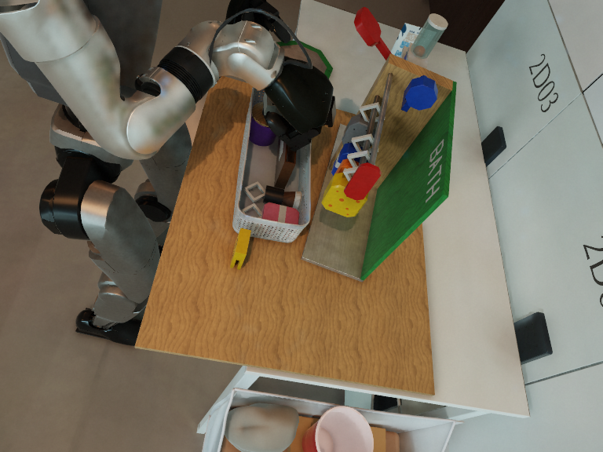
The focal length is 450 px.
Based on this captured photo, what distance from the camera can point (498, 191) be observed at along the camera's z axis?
31.96 inches

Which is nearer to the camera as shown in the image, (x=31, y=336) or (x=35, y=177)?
(x=31, y=336)

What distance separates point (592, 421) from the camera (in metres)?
0.534

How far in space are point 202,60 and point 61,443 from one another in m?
1.022

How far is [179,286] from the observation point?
1.823ft

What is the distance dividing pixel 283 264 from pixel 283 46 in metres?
0.460

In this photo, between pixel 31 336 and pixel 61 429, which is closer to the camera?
pixel 61 429

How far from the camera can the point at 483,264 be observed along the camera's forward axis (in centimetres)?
73.0

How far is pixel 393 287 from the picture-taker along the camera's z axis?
0.646 metres

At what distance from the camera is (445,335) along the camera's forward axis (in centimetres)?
64.1

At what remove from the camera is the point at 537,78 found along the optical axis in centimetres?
77.8

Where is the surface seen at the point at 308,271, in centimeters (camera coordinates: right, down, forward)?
(0.9, 6.3, 61.9)

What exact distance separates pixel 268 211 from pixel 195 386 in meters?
0.795

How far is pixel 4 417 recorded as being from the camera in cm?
106.6

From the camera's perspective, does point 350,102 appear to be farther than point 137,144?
Yes

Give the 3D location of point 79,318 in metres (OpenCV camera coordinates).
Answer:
(-0.583, 0.242, 1.172)

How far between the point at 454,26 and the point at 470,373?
2.089m
